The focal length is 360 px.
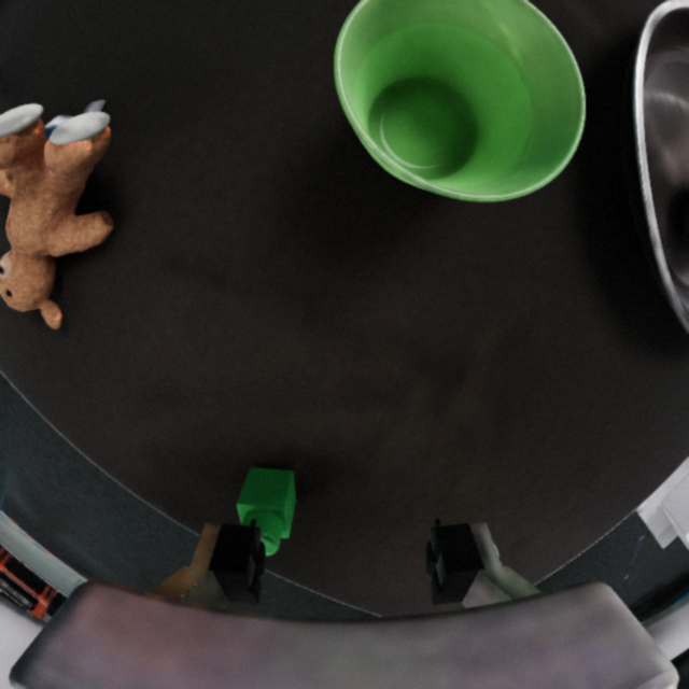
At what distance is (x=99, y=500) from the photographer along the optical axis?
1066 mm

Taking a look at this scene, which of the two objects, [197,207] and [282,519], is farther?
[282,519]

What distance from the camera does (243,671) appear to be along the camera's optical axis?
0.084 feet

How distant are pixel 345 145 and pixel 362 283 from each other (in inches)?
2.78

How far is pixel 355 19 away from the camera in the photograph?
69mm

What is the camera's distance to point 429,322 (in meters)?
0.187

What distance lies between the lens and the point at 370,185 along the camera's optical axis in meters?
0.162

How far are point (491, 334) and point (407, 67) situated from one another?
14.4 centimetres

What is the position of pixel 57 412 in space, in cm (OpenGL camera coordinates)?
(-23.5, -5.6, -22.3)

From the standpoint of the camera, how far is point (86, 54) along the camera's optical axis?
0.127 m

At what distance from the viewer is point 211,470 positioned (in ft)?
0.761

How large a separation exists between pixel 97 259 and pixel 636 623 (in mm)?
258

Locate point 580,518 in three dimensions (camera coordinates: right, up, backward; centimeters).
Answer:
(21.5, -15.9, -24.9)

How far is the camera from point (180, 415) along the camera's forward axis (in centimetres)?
21.5

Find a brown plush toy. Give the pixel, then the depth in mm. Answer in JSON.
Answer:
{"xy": [40, 227], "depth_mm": 135}

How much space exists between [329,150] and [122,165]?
0.119 m

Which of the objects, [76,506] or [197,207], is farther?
[76,506]

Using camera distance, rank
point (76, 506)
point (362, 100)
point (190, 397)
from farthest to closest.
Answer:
point (76, 506) > point (190, 397) > point (362, 100)

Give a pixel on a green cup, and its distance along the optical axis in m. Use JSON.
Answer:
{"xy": [437, 83], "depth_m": 0.135}
